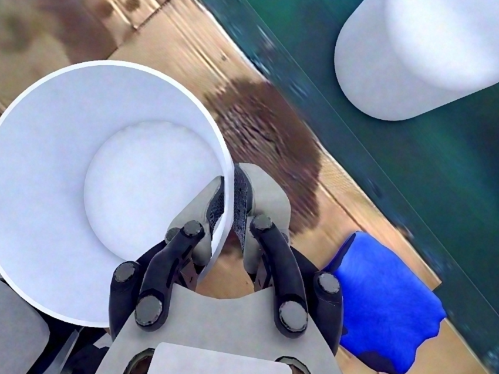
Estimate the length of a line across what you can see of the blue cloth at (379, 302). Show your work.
Real span ~ 13.1 cm
Edges: (343, 347), (408, 267)
Span in pixels = sqrt((408 - 343)**2 + (347 - 267)**2) = 103 px
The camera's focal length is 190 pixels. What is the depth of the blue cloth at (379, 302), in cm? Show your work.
Distance from the camera = focal length * real span / span in pixels = 190 * 13.1 / 103 = 24.2 cm
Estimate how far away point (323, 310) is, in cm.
6.7
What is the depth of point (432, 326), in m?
0.228
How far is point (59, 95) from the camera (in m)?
0.130
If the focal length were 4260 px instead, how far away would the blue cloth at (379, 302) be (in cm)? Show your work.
Distance from the camera = focal length * real span / span in pixels = 4260 * 13.1 / 103 = 541.8 cm
